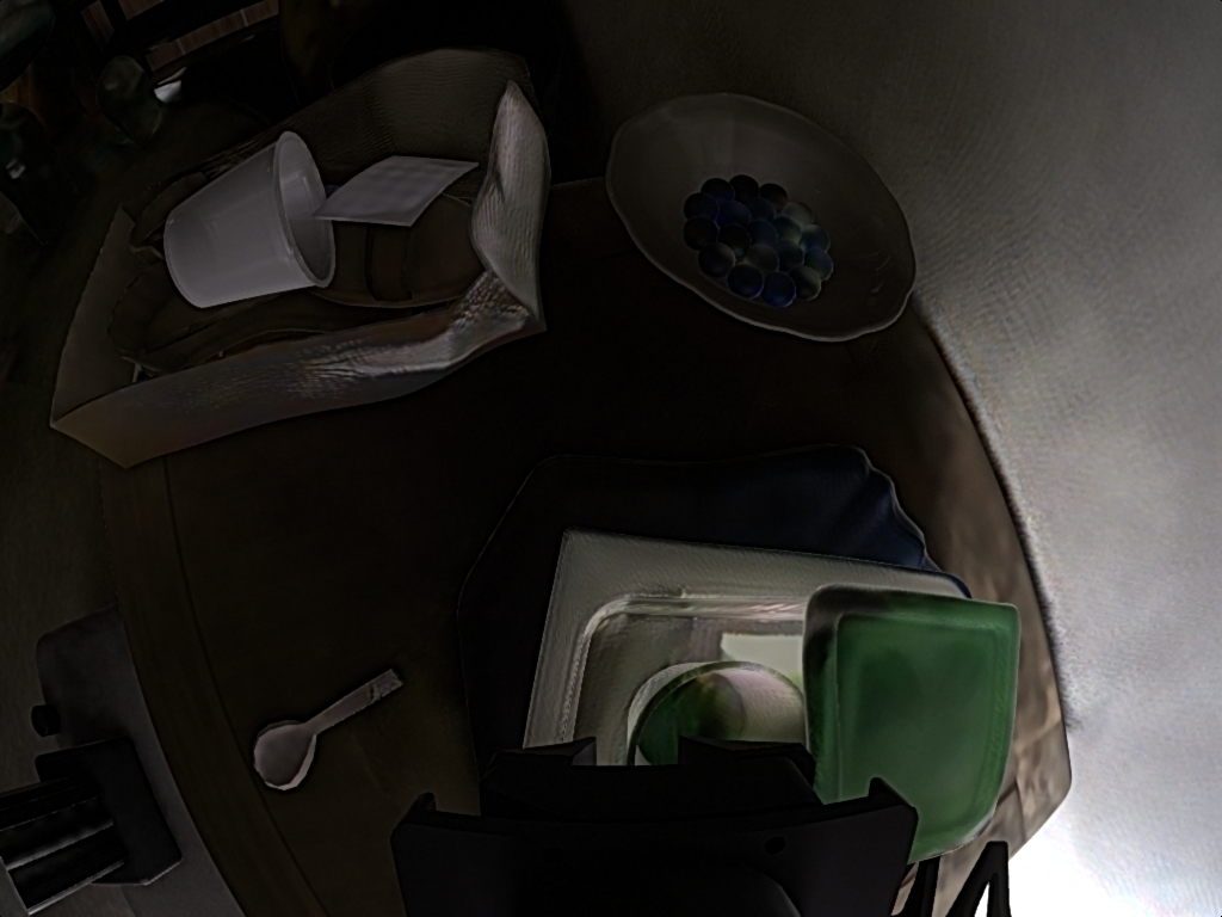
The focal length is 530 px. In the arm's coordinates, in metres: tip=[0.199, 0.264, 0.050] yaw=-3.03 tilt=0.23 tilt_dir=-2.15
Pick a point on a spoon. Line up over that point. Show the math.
Spoon: at (285, 763)
Going straight down, the gripper lands at: (634, 747)
Gap right in the image ≈ -0.173 m
Gap up in the image ≈ -0.042 m
Image right, in the arm's axes = (cos(yaw), sin(yaw)) = (cos(-3.03), sin(-3.03)) = (-0.994, -0.111)
Image up, in the arm's axes = (-sin(yaw), cos(yaw)) = (0.111, -0.994)
Move = gap right × image right + gap up × image up = -0.173 × (-0.994, -0.111) + (-0.042) × (0.111, -0.994) = (0.167, 0.061) m
Target = tip + move = (0.199, 0.264) + (0.167, 0.061) = (0.366, 0.325) m
Distance to move = √(0.167² + 0.061²) = 0.178 m
Lined up before the move (within 0.02 m)? 0.178 ≥ 0.02, so no
